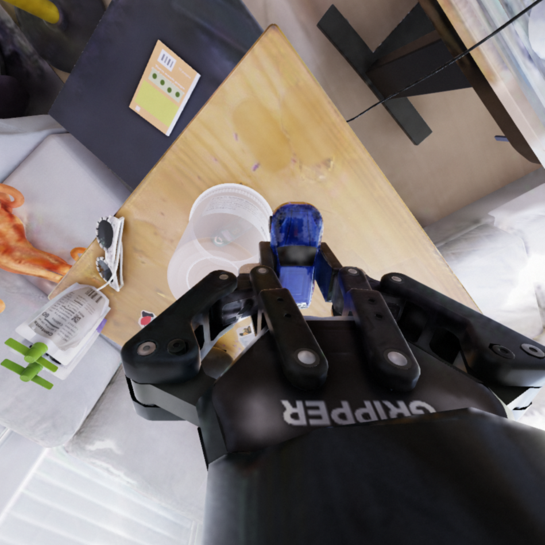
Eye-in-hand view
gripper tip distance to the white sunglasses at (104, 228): 11.5 inches
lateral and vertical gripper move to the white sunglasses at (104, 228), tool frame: left 8.8 inches, down 1.8 inches
